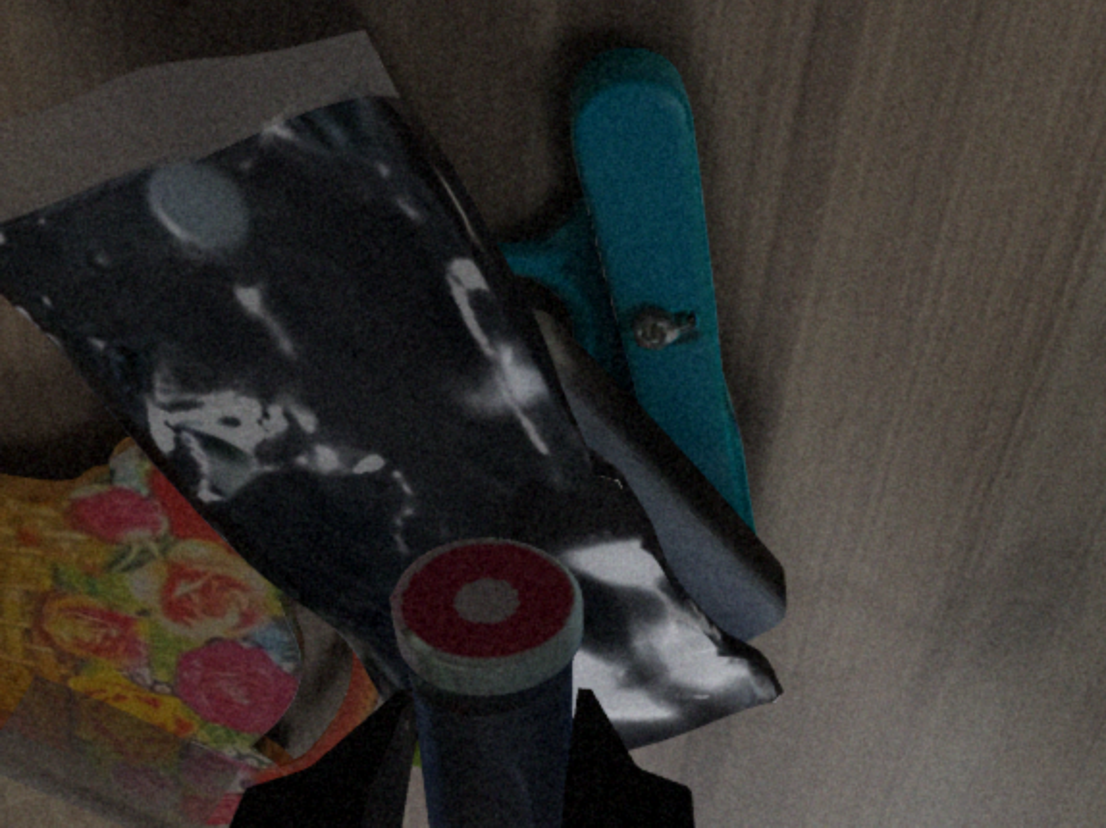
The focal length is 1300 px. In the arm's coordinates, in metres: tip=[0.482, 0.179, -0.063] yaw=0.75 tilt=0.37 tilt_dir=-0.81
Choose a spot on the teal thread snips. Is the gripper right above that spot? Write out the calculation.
Teal thread snips: at (623, 104)
Going straight down, the gripper lands at: (517, 531)
Error right in the image ~ 0.016 m
Error up in the image ~ 0.058 m
Image right, in the arm's axes = (cos(yaw), sin(yaw)) = (cos(0.75), sin(0.75)) = (0.732, 0.682)
Image up, in the arm's axes = (-sin(yaw), cos(yaw)) = (-0.682, 0.732)
Move = error right * image right + error up * image up = 0.016 * (0.732, 0.682) + 0.058 * (-0.682, 0.732) = (-0.028, 0.053) m
Goal = tip + move = (0.482, 0.179) + (-0.028, 0.053) = (0.454, 0.232) m
Distance to move = sqrt((-0.028)**2 + 0.053**2) = 0.060 m
Lined up (within 0.02 m)? 0.060 >= 0.02, so no
